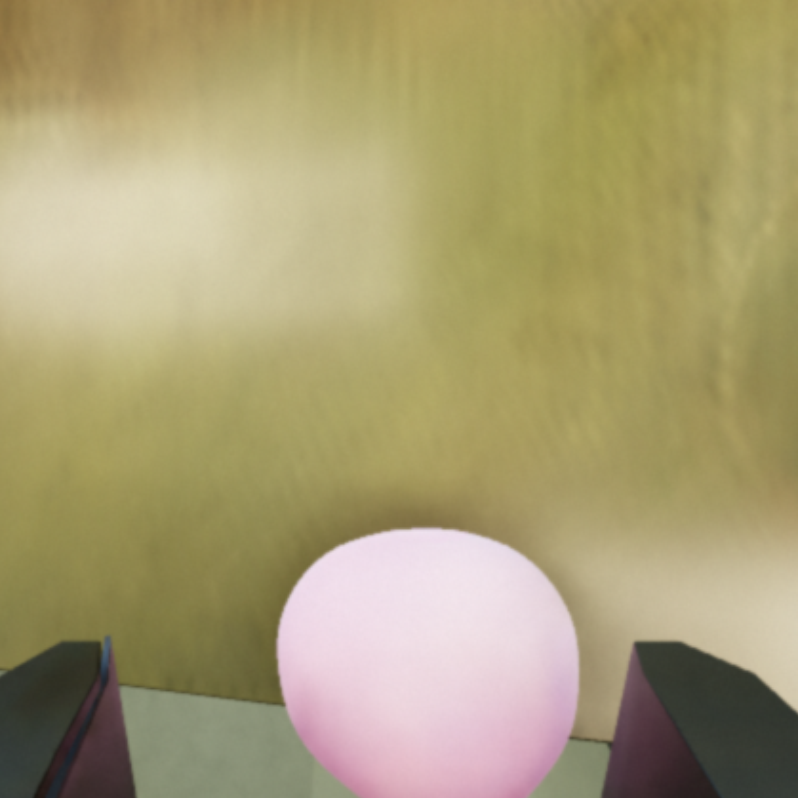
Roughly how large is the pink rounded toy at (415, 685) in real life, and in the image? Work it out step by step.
True size ≈ 3.7 cm
Edge pixels: (338, 778), (524, 556)
Apparent size = √((524 - 338)² + (778 - 556)²) = 290 px
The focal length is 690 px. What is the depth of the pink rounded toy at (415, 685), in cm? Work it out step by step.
Depth = focal length · true size / apparent size = 690 · 3.7 / 290 = 8.8 cm
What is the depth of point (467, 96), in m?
0.13
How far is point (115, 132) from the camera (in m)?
0.14
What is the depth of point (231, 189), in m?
0.14
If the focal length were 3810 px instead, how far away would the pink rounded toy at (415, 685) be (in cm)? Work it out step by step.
Depth = focal length · true size / apparent size = 3810 · 3.7 / 290 = 48.6 cm
